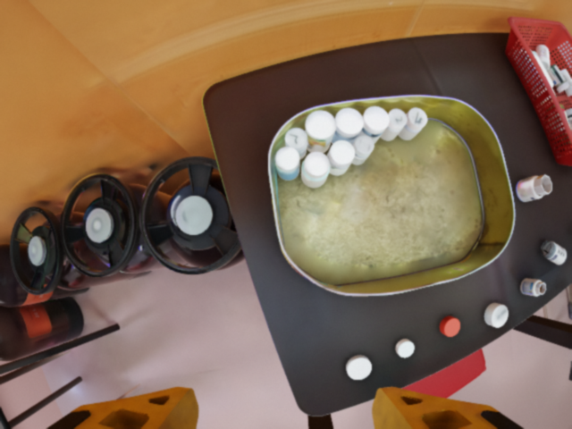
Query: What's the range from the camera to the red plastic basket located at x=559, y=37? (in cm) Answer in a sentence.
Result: The z-distance from the camera to the red plastic basket located at x=559, y=37 is 33.1 centimetres.
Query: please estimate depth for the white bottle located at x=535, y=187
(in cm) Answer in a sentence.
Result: Looking through the camera, the white bottle located at x=535, y=187 is about 31.0 centimetres away.
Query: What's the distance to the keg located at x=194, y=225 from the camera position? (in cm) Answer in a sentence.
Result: Seen from the camera, the keg located at x=194, y=225 lies at a depth of 54.0 centimetres.
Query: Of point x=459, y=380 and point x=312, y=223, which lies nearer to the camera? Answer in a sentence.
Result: Looking at point x=459, y=380 and point x=312, y=223, the camera sits closer to point x=312, y=223.
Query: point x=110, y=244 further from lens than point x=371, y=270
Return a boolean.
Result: true
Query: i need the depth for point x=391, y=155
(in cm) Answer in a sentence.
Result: From the viewpoint of this photo, point x=391, y=155 is 36.3 centimetres away.
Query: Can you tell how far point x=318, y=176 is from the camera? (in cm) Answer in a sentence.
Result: The estimated depth of point x=318, y=176 from the camera is 31.0 centimetres.
